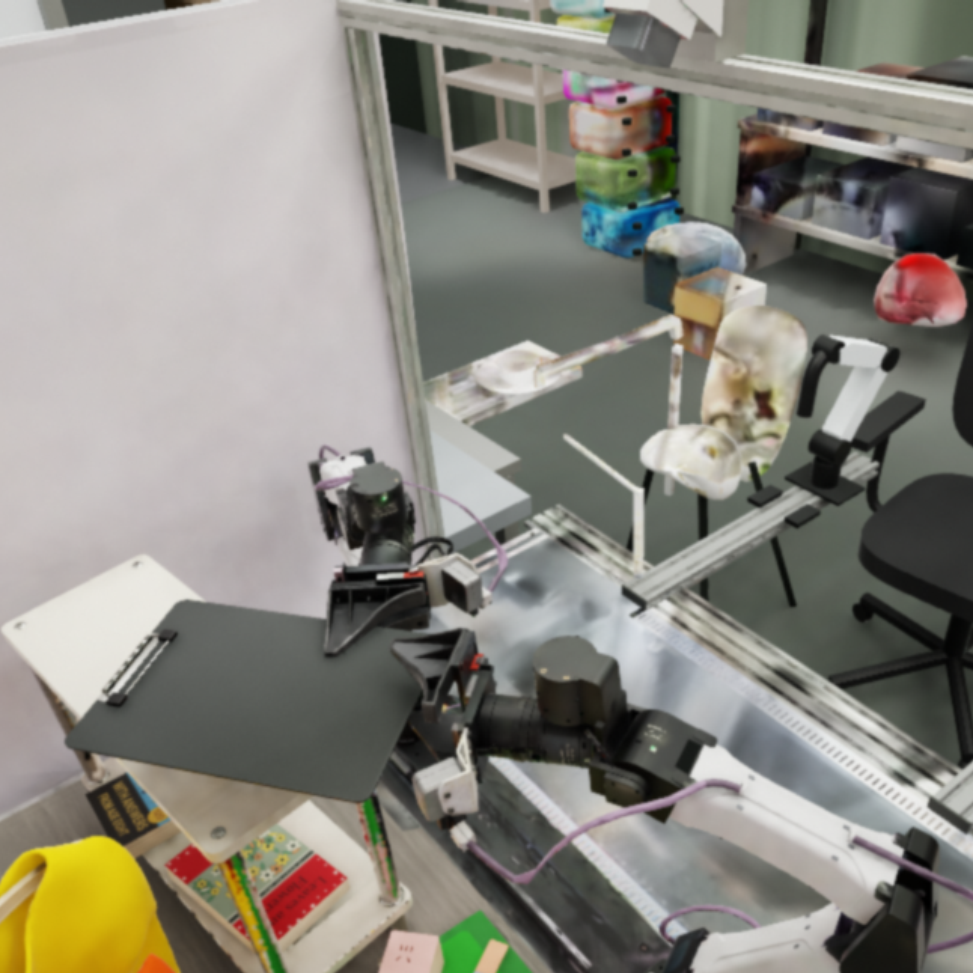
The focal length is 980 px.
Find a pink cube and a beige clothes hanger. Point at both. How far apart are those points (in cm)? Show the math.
Pink cube: at (414, 967), depth: about 113.2 cm
Beige clothes hanger: at (24, 884), depth: about 80.8 cm
Gap across the image: about 34.7 cm
Depth gap = 113.2 - 80.8 = 32.4 cm
Straight-line distance = sqrt(gap across the image^2 + depth gap^2) = sqrt(34.7^2 + 32.4^2) = 47.5 cm
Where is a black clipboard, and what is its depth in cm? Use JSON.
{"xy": [280, 678], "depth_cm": 96.9}
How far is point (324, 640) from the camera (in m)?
1.01
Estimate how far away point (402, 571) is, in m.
1.05
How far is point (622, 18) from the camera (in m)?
0.77
